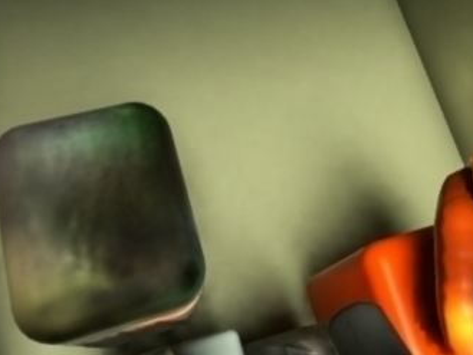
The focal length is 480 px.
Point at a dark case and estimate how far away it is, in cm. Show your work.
Position in the image: (63, 199)
Endpoints: (1, 249), (191, 209)
Size in pixels = √((191 - 1)² + (249 - 209)²) = 194 px
True size ≈ 6.2 cm
Depth = focal length × true size / size in pixels = 480 × 6.2 / 194 = 15.3 cm
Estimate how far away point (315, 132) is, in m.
0.320
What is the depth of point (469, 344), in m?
0.156
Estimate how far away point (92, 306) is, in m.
0.147
